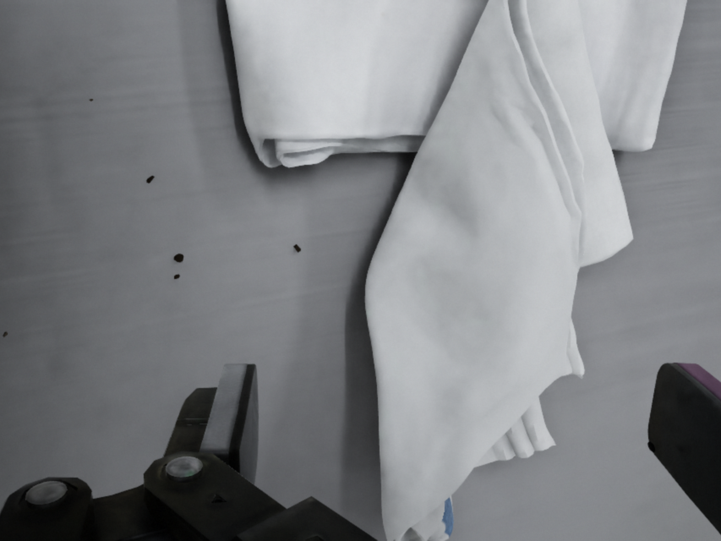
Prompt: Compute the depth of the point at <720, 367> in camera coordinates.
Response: It's 15.8 inches away.

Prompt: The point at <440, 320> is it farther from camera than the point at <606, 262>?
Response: No

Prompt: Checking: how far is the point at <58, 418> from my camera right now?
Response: Its depth is about 10.4 inches.

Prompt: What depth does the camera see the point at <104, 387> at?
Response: Somewhere near 10.6 inches.

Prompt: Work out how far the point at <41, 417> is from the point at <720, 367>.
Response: It comes to 13.6 inches.

